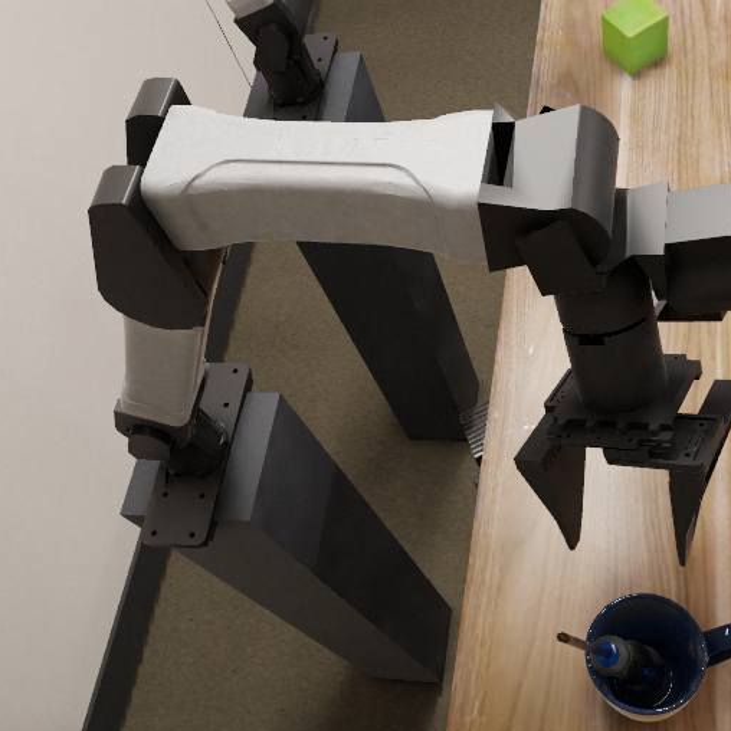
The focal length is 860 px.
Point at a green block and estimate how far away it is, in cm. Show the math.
Position in the image: (623, 42)
Endpoints: (603, 38), (667, 38)
Apparent size = 667 - 603 = 64 px
Physical size: about 7.3 cm
Distance = focal length * physical size / apparent size = 860 * 7.3 / 64 = 98.1 cm
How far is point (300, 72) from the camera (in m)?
1.035
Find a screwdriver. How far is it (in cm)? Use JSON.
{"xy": [612, 658], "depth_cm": 59.1}
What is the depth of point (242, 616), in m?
1.734
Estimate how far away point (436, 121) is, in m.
0.437
